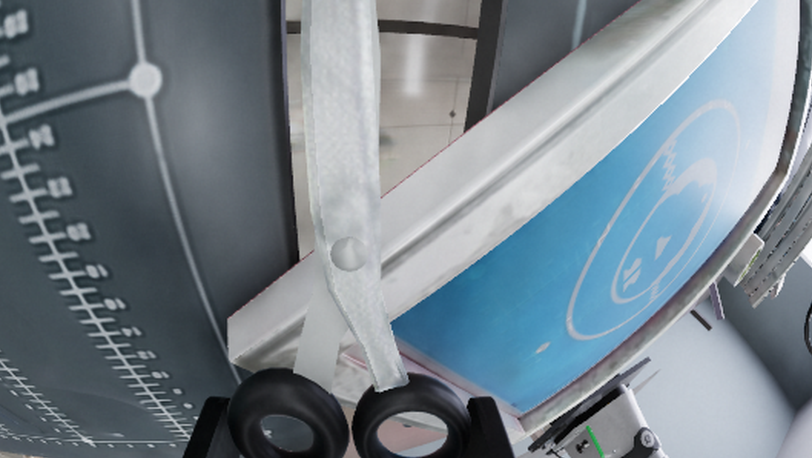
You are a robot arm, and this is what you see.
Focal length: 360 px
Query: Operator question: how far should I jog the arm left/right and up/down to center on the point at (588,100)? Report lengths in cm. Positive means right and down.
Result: 8.3, -8.8
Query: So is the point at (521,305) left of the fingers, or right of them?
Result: right
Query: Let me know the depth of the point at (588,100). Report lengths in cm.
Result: 10.3
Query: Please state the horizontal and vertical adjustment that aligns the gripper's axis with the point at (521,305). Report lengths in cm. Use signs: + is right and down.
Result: 10.9, 4.2
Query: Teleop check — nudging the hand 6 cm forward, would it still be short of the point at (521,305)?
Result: Yep
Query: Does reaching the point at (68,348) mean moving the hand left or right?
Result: left
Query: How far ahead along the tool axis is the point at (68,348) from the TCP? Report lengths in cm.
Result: 3.6
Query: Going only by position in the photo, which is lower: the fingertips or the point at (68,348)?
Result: The fingertips
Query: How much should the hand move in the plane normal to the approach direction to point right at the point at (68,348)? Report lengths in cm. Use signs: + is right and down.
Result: -15.3, 2.7
